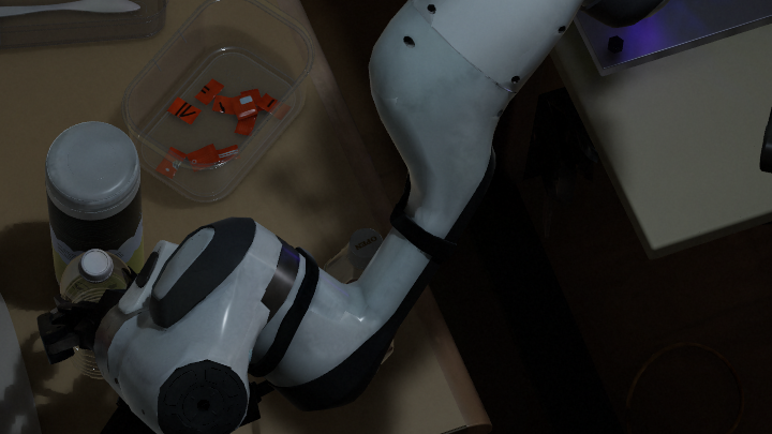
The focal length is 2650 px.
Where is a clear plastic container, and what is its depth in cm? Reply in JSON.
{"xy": [284, 56], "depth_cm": 259.2}
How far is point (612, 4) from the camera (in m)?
2.069
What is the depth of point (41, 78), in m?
2.610
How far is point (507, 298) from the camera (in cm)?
323.0
